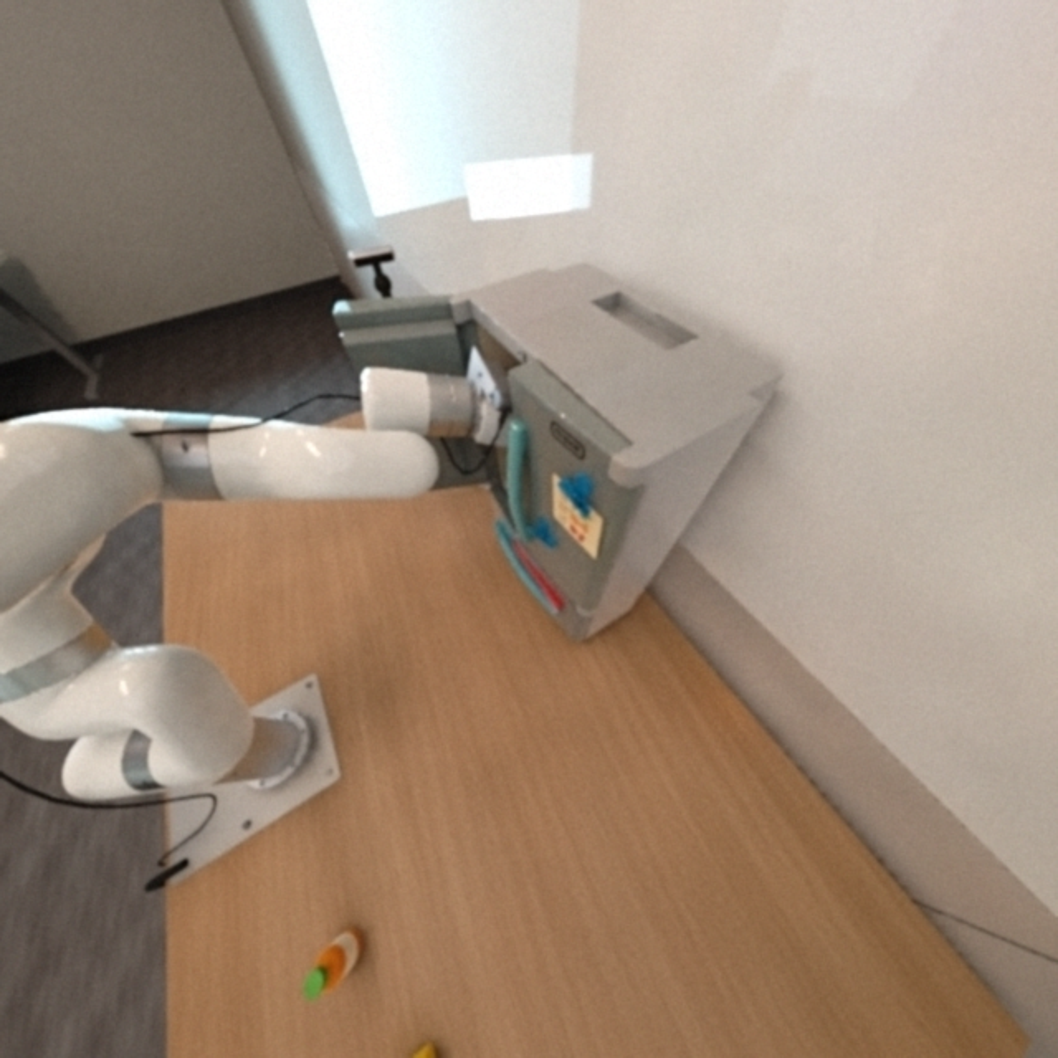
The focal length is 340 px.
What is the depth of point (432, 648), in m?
0.768
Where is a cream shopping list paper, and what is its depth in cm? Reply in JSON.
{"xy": [589, 533], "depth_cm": 39.0}
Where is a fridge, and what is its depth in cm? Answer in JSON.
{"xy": [670, 386], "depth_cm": 33.3}
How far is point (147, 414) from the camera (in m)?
0.325
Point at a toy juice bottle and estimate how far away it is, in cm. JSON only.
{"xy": [341, 964], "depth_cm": 47.6}
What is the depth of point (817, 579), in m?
0.445
